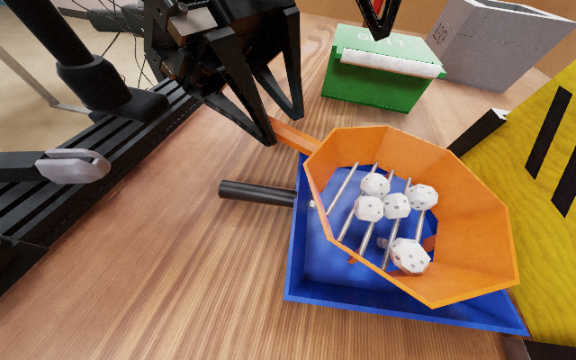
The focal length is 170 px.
Q1. Of the stone at 419,201 and the bin at 350,76, which one is farther from the camera? Use a full sentence.
A1. Of the bin at 350,76 and the stone at 419,201, the camera is farther from the bin.

Q2. Of point 463,28 and the sieve at 458,257, which one is farther from the camera? Use a full sentence.
A2. Of the sieve at 458,257 and point 463,28, the camera is farther from point 463,28.

Q3. Of point 436,315 and point 189,258, which one is farther from the camera? Use a full sentence.
A3. Of point 189,258 and point 436,315, the camera is farther from point 189,258.

Q4. Of point 368,328 and point 155,231, which one is farther from the camera? Use a full sentence.
A4. Of point 155,231 and point 368,328, the camera is farther from point 155,231.

